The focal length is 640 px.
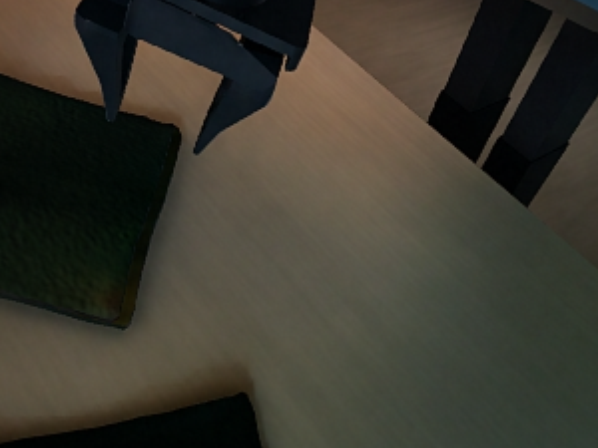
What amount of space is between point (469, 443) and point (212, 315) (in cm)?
14.5

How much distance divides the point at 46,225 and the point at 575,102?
55.9 centimetres

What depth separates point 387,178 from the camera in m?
0.433

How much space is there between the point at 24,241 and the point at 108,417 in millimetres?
101

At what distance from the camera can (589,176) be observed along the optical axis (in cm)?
176.1

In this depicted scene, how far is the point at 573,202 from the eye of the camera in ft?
5.478

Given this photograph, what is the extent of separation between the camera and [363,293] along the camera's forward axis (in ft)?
1.184

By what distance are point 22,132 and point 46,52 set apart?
10.1cm

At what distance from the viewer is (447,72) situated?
197.8cm

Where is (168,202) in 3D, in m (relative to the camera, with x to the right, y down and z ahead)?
(-0.077, -0.012, 0.380)

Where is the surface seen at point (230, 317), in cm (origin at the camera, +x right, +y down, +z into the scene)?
(-3.6, 4.9, 33.3)

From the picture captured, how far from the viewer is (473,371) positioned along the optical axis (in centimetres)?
33.8

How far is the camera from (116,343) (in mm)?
310

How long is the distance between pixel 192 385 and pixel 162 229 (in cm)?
10.0

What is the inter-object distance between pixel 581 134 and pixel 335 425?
1.822 meters

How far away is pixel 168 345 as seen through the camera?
314 mm

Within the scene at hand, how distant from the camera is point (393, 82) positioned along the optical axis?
188.2cm

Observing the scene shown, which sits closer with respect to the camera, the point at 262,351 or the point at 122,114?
the point at 262,351

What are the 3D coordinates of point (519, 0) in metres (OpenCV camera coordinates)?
(0.224, -0.225, 0.668)
